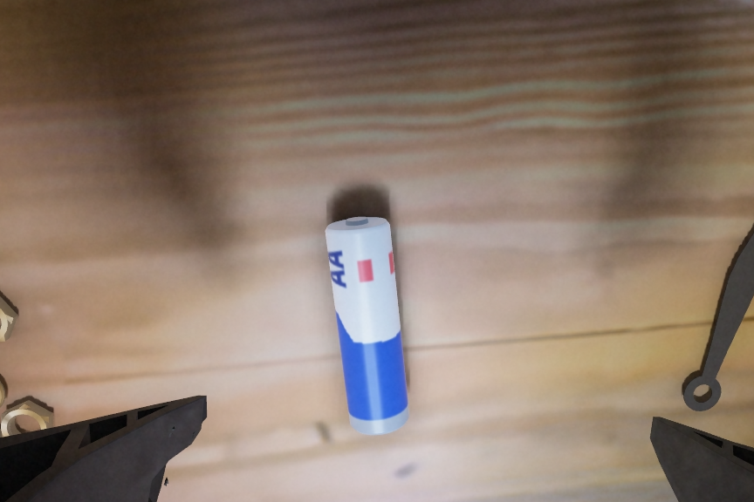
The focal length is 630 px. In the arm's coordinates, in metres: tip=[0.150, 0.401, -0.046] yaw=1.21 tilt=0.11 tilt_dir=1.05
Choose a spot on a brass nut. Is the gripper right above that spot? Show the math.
Brass nut: at (5, 329)
Going straight down, the gripper lands at: (414, 336)
Offset right in the image: about -0.094 m
Offset up in the image: about 0.002 m
Image right, in the arm's axes = (cos(yaw), sin(yaw)) = (cos(1.21), sin(1.21)) = (0.353, 0.936)
Image up, in the arm's axes = (-sin(yaw), cos(yaw)) = (-0.936, 0.353)
Move = offset right * image right + offset up * image up = -0.094 * (0.353, 0.936) + 0.002 * (-0.936, 0.353) = (-0.035, -0.087) m
Goal = tip + move = (0.150, 0.401) + (-0.035, -0.087) = (0.115, 0.314) m
Length of the move = sqrt((-0.035)^2 + (-0.087)^2) = 0.094 m
Lined up (within 0.02 m)? 0.094 >= 0.02, so no
